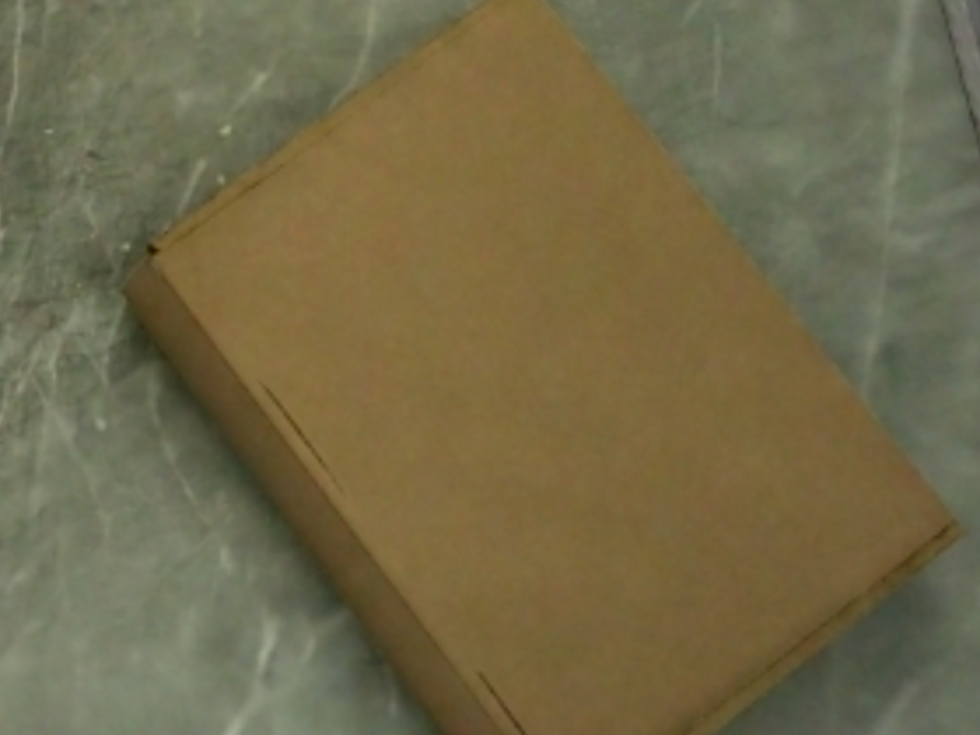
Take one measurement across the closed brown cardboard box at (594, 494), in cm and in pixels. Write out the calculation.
True size ≈ 26.3 cm
Edges: (307, 129), (756, 699)
Size in the image = √((756 - 307)² + (699 - 129)²) = 726 px
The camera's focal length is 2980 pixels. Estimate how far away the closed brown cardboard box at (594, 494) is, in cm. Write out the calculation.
Depth = focal length · true size / size in the image = 2980 · 26.3 / 726 = 108.0 cm
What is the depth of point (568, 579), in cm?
108.9
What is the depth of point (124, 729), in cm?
112.4
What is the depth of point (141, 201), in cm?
118.2
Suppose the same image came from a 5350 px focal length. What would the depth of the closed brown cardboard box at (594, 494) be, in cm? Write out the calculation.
Depth = focal length · true size / size in the image = 5350 · 26.3 / 726 = 193.8 cm
